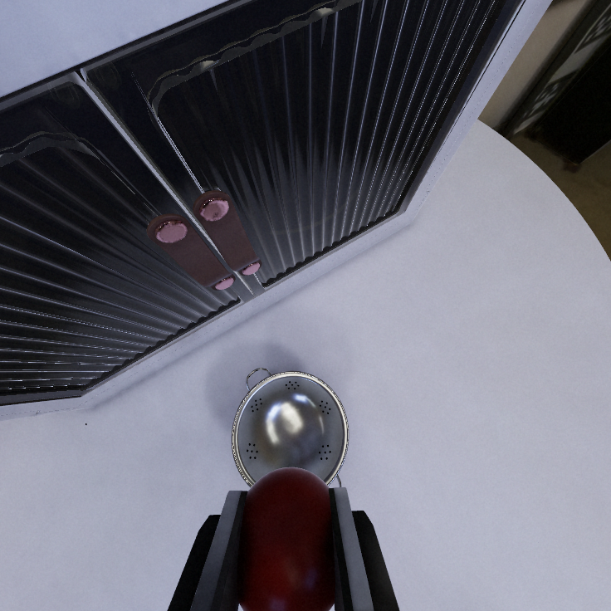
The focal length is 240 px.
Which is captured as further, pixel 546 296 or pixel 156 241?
pixel 546 296

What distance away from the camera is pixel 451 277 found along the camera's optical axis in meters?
0.307

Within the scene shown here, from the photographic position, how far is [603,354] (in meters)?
0.277

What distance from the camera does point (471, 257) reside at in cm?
31.3

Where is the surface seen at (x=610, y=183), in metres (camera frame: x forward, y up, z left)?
(1.163, 0.578, -1.442)

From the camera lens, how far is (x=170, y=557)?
24.2 cm

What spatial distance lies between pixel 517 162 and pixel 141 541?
2.137ft

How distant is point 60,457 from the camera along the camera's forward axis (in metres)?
0.269

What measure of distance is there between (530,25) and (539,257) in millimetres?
260

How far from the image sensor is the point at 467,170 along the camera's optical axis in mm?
348

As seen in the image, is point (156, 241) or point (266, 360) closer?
point (156, 241)

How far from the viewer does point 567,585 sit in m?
0.227

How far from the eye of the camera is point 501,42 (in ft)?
0.445

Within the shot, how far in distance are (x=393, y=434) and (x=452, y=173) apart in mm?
356

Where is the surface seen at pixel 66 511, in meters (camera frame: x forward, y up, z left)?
(0.255, -0.216, 0.251)

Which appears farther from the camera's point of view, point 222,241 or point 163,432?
point 163,432

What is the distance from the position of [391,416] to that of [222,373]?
196mm
